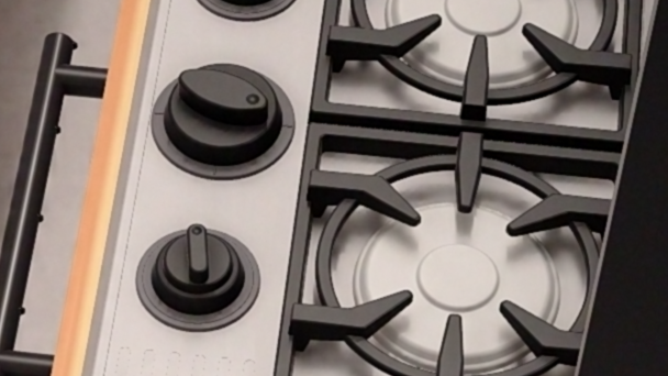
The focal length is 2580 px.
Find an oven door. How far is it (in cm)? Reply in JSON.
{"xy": [15, 258], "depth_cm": 110.0}
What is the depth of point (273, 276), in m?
1.015
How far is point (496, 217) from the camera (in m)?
1.024
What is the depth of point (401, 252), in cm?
101.4
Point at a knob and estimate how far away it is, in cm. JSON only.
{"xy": [211, 109], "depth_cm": 103.6}
